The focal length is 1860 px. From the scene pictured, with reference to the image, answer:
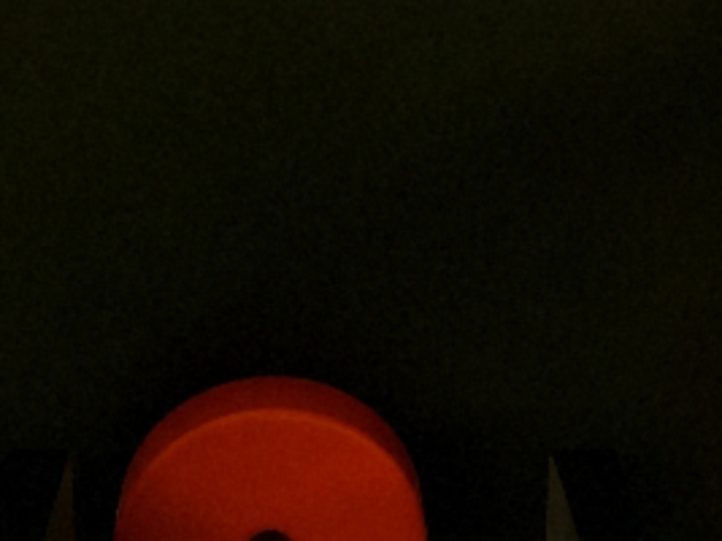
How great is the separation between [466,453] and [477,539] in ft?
0.037

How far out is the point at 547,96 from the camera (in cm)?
19.8

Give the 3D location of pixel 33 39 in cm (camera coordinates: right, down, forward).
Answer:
(-3.4, -2.4, 19.3)

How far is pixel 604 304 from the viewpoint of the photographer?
207mm

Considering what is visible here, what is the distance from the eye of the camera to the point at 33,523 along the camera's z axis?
0.177 m

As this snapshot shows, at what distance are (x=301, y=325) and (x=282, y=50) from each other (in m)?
0.031

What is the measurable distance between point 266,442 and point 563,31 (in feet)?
0.177

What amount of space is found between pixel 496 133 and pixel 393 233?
0.051ft

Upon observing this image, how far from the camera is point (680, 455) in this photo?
0.702 ft

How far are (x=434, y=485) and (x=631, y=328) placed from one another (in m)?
0.029

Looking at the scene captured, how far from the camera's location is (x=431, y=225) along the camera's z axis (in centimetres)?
20.3

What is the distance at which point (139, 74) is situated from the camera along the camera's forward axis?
0.195 m

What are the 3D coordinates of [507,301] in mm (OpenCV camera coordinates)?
(16, 3, 206)

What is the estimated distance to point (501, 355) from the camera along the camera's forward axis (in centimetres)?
20.8

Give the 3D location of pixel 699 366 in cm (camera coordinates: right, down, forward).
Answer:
(3.8, 1.1, 21.0)

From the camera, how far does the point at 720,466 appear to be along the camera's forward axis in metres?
0.215

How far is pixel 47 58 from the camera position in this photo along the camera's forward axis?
0.194 m

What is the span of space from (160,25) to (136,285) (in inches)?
1.15
